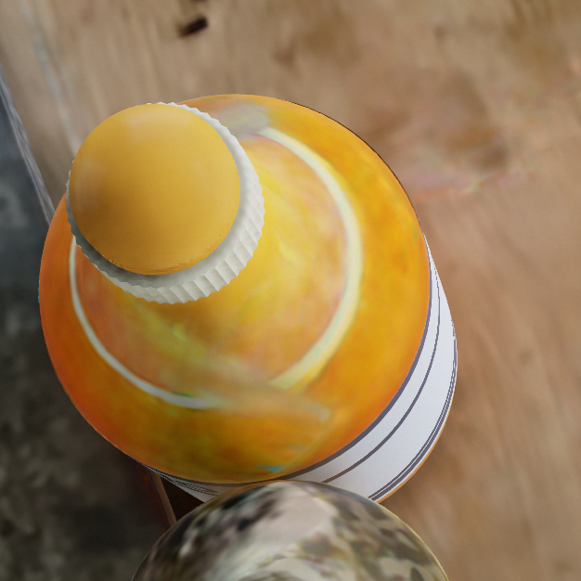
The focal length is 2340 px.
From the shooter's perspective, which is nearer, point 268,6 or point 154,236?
point 154,236

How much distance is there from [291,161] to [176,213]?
0.189ft

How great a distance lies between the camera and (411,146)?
0.540 meters

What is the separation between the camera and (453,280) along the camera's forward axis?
533 millimetres

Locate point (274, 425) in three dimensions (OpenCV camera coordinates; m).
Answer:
(-0.003, 0.024, 0.411)

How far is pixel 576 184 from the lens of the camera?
20.99 inches

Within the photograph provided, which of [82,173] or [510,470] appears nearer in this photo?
[82,173]

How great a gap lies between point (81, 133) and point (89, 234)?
199mm

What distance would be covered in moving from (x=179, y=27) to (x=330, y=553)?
7.45 inches

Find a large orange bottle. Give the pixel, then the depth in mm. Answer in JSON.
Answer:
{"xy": [322, 337], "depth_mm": 405}

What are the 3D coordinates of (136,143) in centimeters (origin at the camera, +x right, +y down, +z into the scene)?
(-2.3, -2.2, 35.7)

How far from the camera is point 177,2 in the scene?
55.4 cm

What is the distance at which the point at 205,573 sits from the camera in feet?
1.312

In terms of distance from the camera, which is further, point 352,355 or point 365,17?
point 365,17

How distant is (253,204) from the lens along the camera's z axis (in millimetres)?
361

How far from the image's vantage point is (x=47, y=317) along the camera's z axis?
42.5cm

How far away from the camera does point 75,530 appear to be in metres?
0.518

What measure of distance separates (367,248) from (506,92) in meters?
0.139
